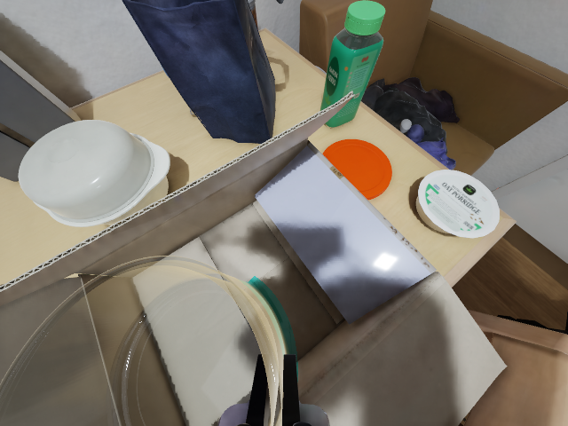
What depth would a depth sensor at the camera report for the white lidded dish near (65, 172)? In this image, the depth of the white lidded dish near (65, 172) is roughly 0.27 m.
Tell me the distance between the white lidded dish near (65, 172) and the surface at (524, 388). The real-world distance between the white lidded dish near (65, 172) and the surface at (524, 388) is approximately 0.65 m.
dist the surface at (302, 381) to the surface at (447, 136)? The direct distance between the surface at (302, 381) and the surface at (447, 136) works out to 1.14 m.
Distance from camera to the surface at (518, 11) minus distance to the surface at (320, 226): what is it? In this image, the surface at (518, 11) is behind the surface at (320, 226) by roughly 0.37 m.
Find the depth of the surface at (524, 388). The surface at (524, 388) sits 0.21 m from the camera.
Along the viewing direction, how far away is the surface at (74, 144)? The z-distance from the camera to the surface at (74, 144) is 0.28 m.
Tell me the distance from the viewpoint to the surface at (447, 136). The depth at the surface at (447, 136) is 0.88 m.
